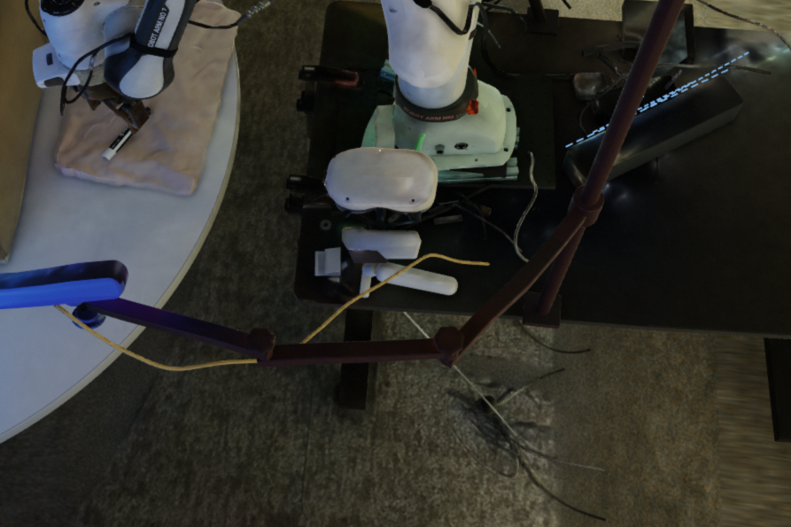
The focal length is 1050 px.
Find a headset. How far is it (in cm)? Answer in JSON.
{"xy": [376, 183], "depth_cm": 156.5}
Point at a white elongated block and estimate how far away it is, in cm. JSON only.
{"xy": [373, 250], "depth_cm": 169.6}
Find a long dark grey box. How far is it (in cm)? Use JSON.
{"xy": [655, 135], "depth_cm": 179.5}
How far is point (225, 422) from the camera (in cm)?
235.3
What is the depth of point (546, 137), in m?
1.847
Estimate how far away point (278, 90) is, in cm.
276.4
